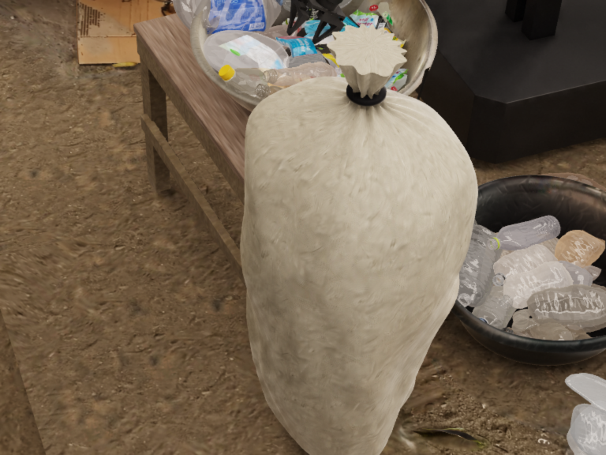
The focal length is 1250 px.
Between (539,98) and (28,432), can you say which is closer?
(28,432)

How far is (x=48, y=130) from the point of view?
350.8 centimetres

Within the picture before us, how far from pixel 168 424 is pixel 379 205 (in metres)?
0.838

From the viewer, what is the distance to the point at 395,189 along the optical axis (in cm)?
224.6

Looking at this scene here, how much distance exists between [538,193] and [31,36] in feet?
5.433

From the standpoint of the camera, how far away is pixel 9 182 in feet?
10.971

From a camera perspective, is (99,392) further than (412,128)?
Yes

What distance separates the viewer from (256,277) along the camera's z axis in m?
2.400

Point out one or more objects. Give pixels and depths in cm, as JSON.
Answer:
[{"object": "white woven sack", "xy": [334, 225], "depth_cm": 224.5}, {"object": "bottle", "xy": [578, 298], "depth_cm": 293.6}]

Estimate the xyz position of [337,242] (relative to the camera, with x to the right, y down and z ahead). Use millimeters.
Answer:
(62, 26, 2247)

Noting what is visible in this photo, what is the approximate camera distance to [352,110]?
230.9cm

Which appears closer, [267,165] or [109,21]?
[267,165]

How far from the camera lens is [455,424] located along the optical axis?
9.186 ft

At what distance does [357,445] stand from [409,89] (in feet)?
2.503

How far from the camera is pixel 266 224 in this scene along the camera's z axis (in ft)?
7.675

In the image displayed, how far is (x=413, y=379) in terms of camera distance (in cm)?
261.5

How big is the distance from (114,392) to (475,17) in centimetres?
151.7

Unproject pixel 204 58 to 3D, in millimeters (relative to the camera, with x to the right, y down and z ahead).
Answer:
(-215, -369, 2741)
